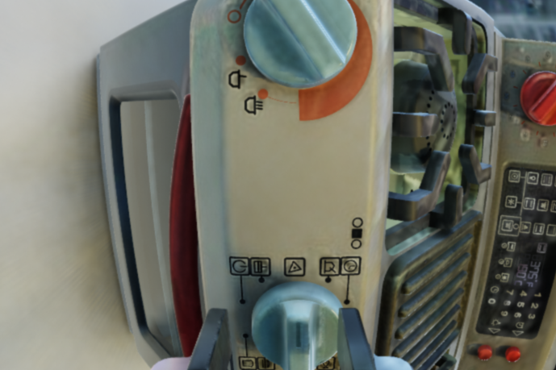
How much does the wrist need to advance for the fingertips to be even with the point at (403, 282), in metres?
Roughly 0.042 m ahead of the tips.

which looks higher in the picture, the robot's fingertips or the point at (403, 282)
The point at (403, 282) is higher in the picture.

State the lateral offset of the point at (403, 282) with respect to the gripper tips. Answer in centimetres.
Around 5.7 cm right.

